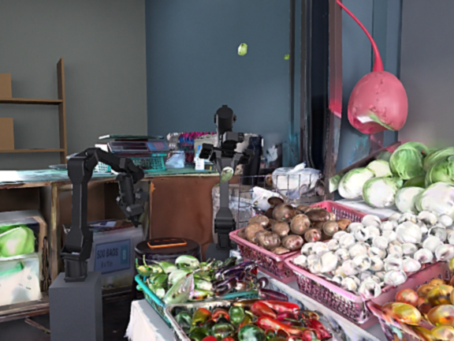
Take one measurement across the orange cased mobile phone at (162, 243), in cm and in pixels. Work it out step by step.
True size ≈ 17.0 cm
Edges: (148, 245), (185, 241)
Size in pixels = √((185 - 148)² + (245 - 241)²) = 37 px
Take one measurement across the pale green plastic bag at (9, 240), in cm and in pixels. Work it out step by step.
True size ≈ 12.4 cm
Edges: (8, 230), (13, 256)
Size in pixels = √((13 - 8)² + (256 - 230)²) = 26 px
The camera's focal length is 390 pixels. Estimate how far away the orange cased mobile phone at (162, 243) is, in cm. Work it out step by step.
Distance from the camera = focal length · true size / size in pixels = 390 · 17.0 / 37 = 179.2 cm
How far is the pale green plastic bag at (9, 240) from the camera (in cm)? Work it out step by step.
Distance from the camera = focal length · true size / size in pixels = 390 · 12.4 / 26 = 186.0 cm
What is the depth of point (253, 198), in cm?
142.0
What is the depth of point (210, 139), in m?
2.089
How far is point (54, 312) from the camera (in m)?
1.218
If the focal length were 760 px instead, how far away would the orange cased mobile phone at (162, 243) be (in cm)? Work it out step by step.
Distance from the camera = focal length · true size / size in pixels = 760 · 17.0 / 37 = 349.2 cm
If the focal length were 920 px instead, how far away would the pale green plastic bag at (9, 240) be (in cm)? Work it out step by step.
Distance from the camera = focal length · true size / size in pixels = 920 · 12.4 / 26 = 438.8 cm
